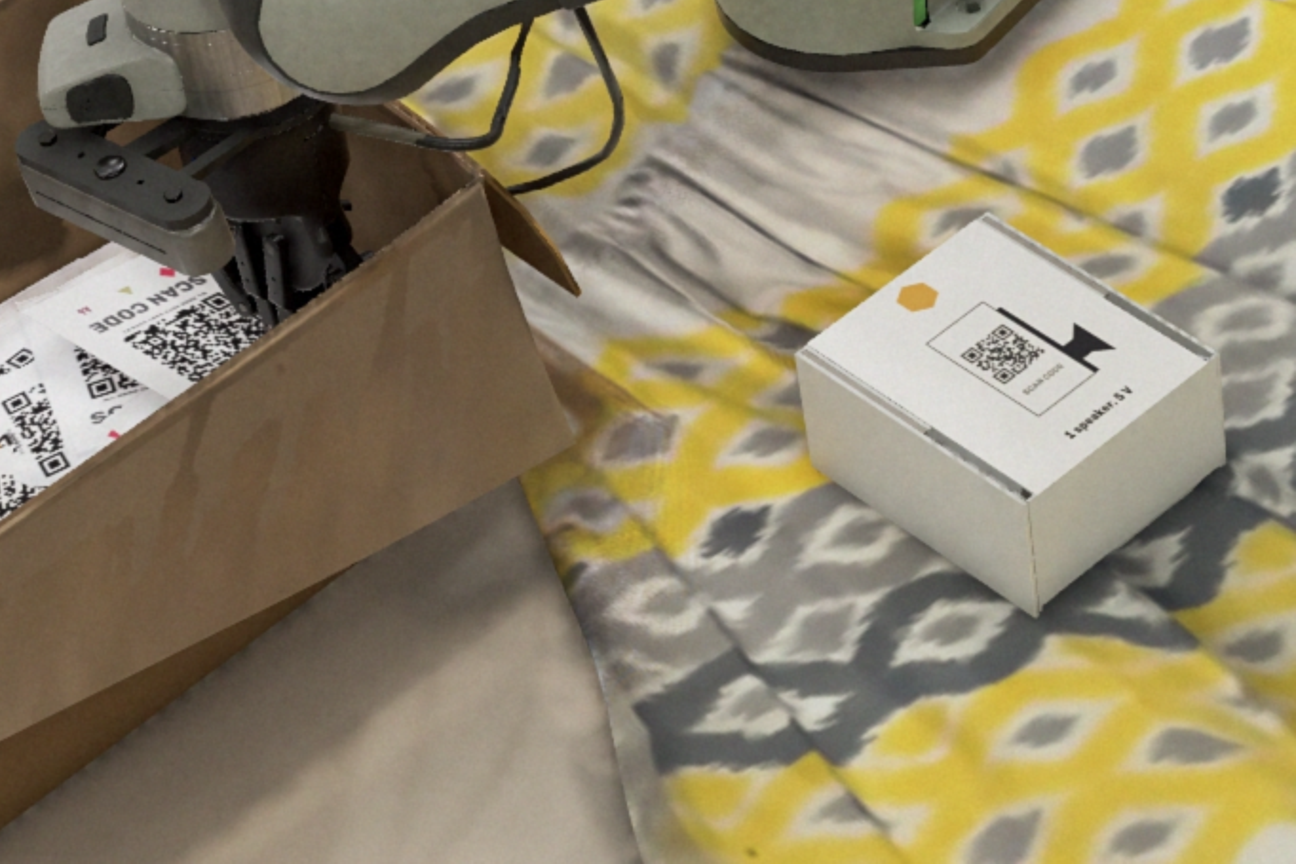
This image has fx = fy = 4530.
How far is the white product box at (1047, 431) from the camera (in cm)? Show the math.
Real size ≈ 16.8 cm
Endpoints: (859, 304), (1164, 511)
Size in the image = √((1164 - 859)² + (511 - 304)²) = 369 px
Distance = focal length · real size / size in the image = 4530 · 16.8 / 369 = 206.2 cm
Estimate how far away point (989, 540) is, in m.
2.015
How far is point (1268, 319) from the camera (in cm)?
213.5
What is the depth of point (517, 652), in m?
2.058
